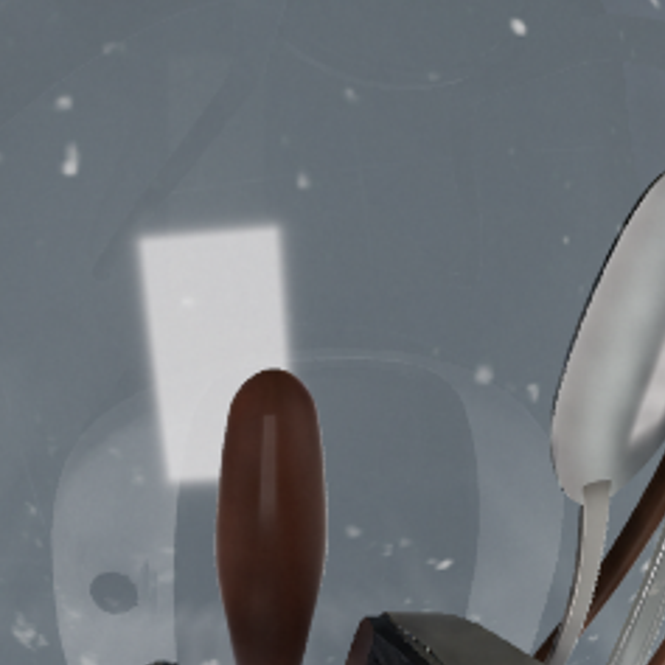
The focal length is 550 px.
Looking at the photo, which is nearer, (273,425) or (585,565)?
(273,425)

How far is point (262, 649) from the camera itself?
0.252 ft

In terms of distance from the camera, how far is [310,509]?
0.236 ft

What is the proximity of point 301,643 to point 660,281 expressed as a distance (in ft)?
0.273

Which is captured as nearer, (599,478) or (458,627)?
(458,627)

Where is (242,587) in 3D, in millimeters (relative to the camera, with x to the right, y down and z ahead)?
(-12, 37, 73)

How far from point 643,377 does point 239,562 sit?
0.249 ft

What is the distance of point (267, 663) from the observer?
78mm

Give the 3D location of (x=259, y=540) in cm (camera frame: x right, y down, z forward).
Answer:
(-0.9, 2.8, 7.1)

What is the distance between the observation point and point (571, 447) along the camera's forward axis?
8.8cm

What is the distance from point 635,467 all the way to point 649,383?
0.016m

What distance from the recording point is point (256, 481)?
0.068 m

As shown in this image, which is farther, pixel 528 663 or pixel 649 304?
pixel 649 304

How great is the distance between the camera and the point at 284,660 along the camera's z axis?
0.079 metres

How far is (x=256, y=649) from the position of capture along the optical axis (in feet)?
0.252

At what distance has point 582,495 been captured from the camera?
3.51 inches
